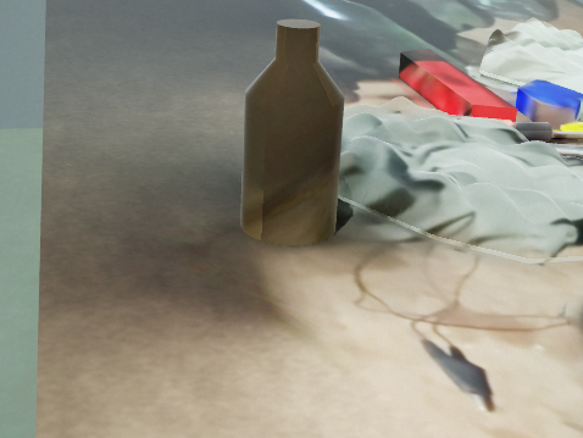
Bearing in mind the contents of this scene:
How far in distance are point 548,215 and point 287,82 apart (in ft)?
0.537

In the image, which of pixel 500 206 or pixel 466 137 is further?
pixel 466 137

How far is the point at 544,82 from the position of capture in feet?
2.854

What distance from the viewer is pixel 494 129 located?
711 millimetres

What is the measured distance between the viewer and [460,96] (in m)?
0.792

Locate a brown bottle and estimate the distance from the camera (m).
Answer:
[290,129], 0.545 m

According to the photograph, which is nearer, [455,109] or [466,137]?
[466,137]

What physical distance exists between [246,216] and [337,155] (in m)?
0.062

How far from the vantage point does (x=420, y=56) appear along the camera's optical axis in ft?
2.977

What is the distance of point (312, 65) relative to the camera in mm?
550

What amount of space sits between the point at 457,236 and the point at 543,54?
43.0 centimetres

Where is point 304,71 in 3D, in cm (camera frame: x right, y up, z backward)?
(0.7, 8.0, -54.7)

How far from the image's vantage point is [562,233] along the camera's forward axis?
0.557 meters

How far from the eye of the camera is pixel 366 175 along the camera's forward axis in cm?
62.1

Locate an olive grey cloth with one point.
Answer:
[406,170]

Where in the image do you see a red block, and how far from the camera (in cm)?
(479, 100), 78.2 cm

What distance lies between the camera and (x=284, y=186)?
55.7 cm

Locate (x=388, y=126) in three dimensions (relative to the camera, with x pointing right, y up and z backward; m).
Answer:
(0.069, 0.066, -0.715)

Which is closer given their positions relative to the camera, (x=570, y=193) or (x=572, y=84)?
(x=570, y=193)
